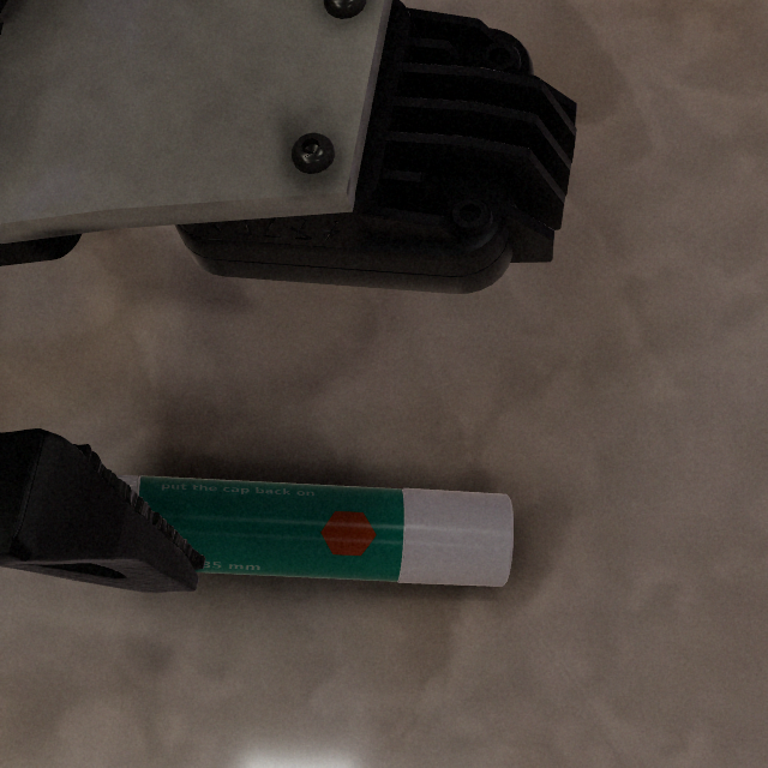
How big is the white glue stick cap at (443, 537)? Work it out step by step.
Physical size: about 2.2 cm
Edge pixels: (405, 535), (513, 541)
Size in pixels = sqrt((513 - 405)^2 + (541 - 535)^2) = 108 px
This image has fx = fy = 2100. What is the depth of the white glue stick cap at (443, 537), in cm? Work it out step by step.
Depth = focal length * physical size / size in pixels = 2100 * 2.2 / 108 = 42.8 cm
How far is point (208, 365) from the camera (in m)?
0.447
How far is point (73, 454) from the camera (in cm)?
31.8
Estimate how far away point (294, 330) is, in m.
0.451
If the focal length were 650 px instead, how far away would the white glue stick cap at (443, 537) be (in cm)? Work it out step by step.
Depth = focal length * physical size / size in pixels = 650 * 2.2 / 108 = 13.2 cm
